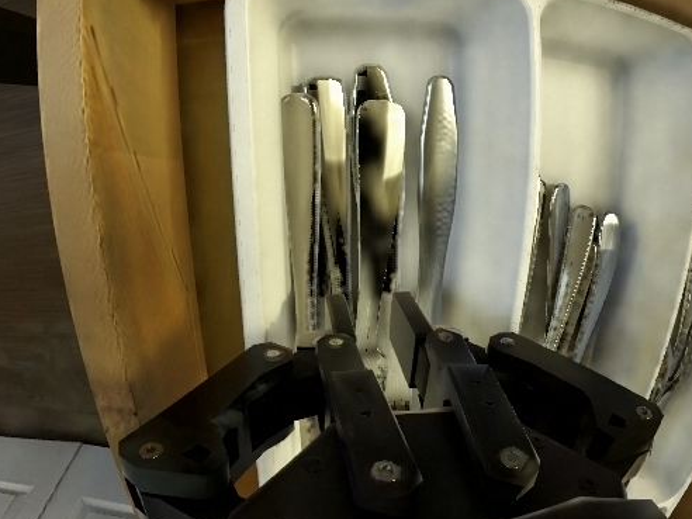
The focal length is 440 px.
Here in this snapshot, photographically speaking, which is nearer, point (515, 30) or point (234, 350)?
point (515, 30)

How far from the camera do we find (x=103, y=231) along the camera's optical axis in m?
0.097

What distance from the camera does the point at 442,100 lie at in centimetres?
17.1

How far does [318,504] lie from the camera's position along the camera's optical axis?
0.070 m

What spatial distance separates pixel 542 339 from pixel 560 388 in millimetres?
118

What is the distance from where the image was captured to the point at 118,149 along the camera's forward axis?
4.20 inches

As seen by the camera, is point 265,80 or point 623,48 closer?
point 265,80

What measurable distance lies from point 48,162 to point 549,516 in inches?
4.75

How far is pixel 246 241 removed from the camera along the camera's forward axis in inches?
5.25

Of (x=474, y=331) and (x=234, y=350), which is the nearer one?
(x=474, y=331)

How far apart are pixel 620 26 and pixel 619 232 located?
0.098m

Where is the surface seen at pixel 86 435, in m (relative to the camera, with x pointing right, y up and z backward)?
(-0.771, -0.532, -1.068)

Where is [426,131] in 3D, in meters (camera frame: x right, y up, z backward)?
(0.034, 0.053, -0.175)

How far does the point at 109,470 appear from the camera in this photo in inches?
37.93

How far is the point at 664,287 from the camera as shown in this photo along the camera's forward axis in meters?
0.167

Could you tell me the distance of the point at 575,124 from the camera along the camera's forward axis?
7.19 inches

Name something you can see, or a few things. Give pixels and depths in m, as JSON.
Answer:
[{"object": "metal utensil", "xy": [554, 269], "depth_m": 0.195}]

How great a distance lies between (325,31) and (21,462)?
1377 millimetres
